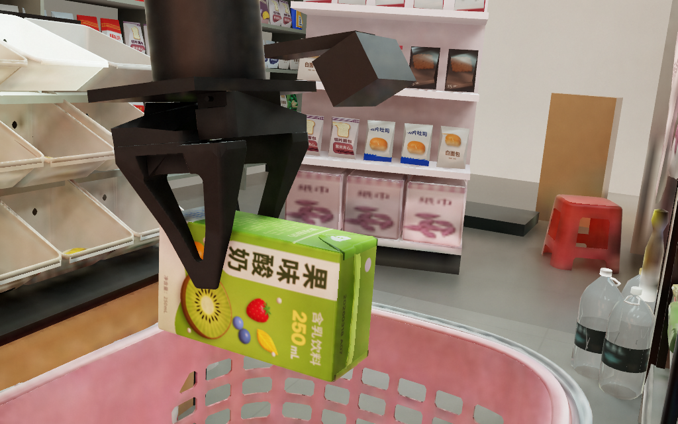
depth order the green drink carton at [276, 300] vs the spot at pixel [618, 354] - farther = spot at pixel [618, 354]
camera range to the spot at pixel [216, 85] (millimeters) = 294
the spot at pixel [91, 256] camera range (millimeters) = 1398
the spot at pixel [68, 204] camera range (millimeters) = 1586
the spot at pixel [277, 134] vs the spot at pixel [34, 373] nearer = spot at pixel [277, 134]
